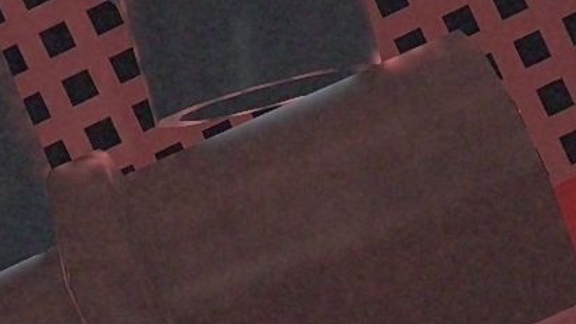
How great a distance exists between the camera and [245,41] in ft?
0.584

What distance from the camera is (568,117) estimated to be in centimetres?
21.1

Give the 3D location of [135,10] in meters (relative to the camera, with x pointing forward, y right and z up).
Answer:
(0.186, -0.019, 0.019)

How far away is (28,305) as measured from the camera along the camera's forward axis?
179mm

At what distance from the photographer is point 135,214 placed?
0.177 metres

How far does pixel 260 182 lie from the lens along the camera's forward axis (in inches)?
6.90

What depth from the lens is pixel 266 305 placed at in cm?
17.1

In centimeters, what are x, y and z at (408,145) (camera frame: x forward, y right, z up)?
(17.3, 1.4, 0.2)

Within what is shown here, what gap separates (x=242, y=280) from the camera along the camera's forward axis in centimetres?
17.1

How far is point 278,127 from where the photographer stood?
182mm
